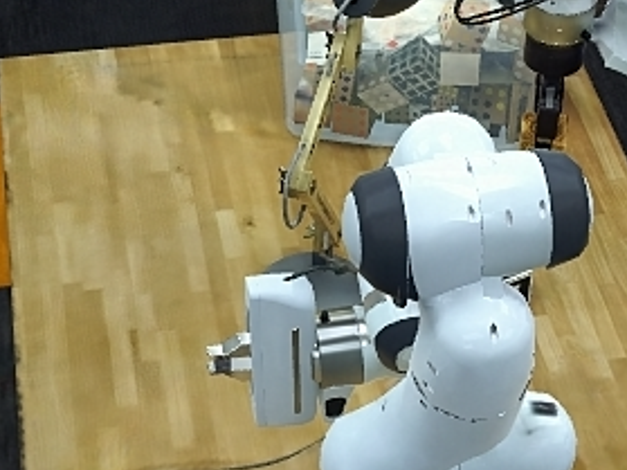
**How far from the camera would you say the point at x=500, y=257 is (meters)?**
It's about 1.58 meters away.

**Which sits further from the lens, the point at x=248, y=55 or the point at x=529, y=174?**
That would be the point at x=248, y=55.

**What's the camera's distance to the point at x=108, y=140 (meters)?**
Maybe 2.79 meters.

